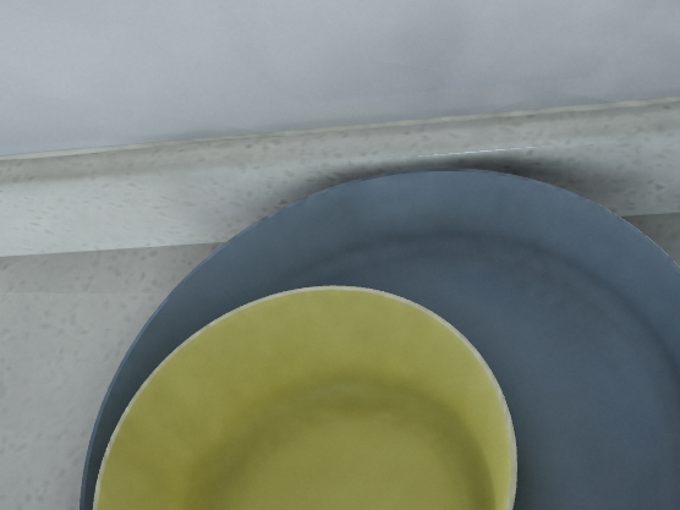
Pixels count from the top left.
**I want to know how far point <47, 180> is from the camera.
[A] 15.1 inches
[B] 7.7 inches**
A

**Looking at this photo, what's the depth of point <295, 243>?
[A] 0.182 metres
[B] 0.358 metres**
B

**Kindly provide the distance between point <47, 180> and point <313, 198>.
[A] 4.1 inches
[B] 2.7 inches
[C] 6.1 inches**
A

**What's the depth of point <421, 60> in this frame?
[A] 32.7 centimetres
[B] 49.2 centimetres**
A

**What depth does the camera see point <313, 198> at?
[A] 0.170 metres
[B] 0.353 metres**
B

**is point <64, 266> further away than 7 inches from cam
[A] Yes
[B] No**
A

